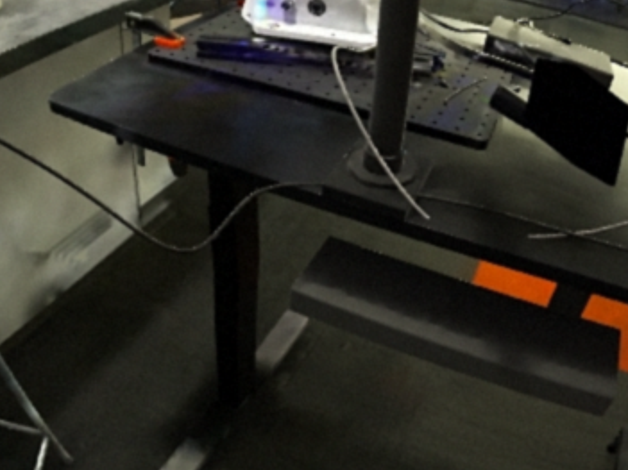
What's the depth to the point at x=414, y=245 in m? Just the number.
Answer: 1.97
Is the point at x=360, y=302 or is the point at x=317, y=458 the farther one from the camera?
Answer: point at x=317, y=458
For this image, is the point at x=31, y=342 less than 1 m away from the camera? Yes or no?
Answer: no
